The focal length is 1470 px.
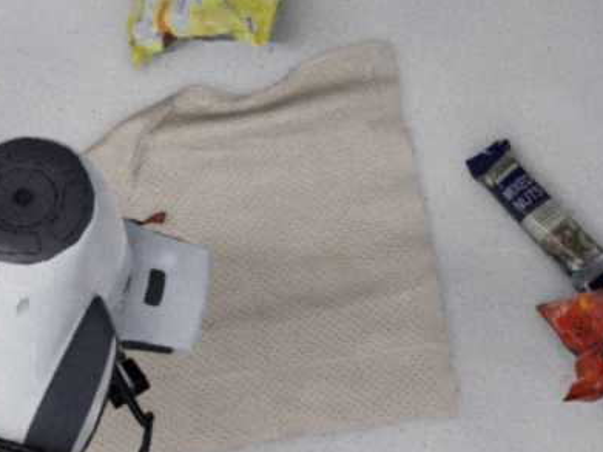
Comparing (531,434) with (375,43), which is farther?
(375,43)

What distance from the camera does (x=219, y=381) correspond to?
3.995ft

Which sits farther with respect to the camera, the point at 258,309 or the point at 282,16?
the point at 282,16

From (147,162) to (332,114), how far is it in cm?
16.8

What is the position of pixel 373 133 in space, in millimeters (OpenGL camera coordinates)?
(64, 81, -1292)

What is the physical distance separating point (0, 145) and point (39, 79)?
604mm

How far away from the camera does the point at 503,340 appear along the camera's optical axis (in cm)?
123.0

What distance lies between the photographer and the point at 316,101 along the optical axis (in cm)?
130.1

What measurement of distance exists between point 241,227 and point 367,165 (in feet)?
0.41

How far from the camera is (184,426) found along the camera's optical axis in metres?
1.21

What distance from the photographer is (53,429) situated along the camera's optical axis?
2.381 ft

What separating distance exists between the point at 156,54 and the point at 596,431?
1.666 feet

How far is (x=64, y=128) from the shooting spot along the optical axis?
1.30 m

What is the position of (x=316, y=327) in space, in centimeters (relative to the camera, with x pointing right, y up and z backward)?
(1.3, -8.5, -123.2)

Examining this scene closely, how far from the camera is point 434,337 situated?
4.027 feet

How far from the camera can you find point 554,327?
48.23 inches

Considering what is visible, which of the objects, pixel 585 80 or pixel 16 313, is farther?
pixel 585 80

